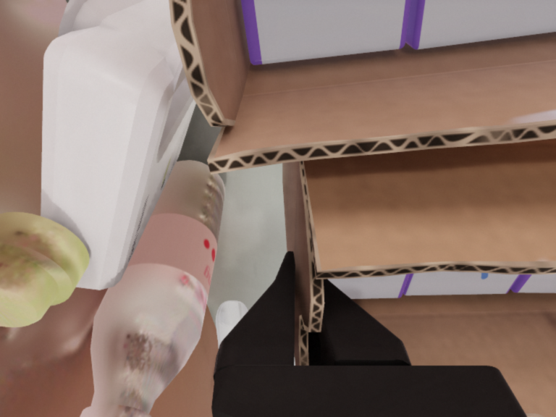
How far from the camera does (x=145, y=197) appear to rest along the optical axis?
0.15m

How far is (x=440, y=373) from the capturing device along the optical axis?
7.7cm

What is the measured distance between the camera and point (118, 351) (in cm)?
16.4

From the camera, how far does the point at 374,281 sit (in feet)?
0.58

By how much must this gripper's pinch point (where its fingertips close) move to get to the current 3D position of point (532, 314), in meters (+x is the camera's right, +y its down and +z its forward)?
(0.132, 0.033, 0.021)

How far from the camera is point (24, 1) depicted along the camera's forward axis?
0.620 ft

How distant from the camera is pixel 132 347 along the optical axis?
0.17 metres

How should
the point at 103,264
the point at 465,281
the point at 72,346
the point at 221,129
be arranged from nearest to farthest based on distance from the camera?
the point at 221,129, the point at 103,264, the point at 465,281, the point at 72,346

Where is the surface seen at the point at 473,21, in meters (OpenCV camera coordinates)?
(0.072, -0.069, 0.120)

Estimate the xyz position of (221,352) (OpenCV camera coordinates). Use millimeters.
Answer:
(-15, 37, 83)

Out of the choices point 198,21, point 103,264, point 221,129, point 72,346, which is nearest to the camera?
point 198,21

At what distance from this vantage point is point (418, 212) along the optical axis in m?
0.09

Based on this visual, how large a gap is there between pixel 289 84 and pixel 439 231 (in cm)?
7.2

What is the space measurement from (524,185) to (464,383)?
6.3cm

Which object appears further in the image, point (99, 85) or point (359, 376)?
point (99, 85)

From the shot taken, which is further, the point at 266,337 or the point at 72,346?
the point at 72,346

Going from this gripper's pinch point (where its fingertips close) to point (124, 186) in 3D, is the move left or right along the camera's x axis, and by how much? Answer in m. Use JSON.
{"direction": "left", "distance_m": 0.070}

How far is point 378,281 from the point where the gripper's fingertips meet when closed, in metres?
0.05

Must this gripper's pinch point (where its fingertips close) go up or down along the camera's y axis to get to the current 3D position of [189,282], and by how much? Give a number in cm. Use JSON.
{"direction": "down", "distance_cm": 2.0}

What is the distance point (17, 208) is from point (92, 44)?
0.379 feet

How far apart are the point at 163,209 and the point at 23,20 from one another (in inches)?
5.35

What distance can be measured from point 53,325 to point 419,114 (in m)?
0.22

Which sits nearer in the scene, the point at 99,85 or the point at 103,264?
the point at 99,85

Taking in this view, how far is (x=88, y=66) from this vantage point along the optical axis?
101mm

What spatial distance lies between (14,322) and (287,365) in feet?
0.40

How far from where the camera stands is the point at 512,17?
11.9 cm

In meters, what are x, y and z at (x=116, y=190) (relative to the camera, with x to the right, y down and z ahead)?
(-0.065, -0.007, 0.130)
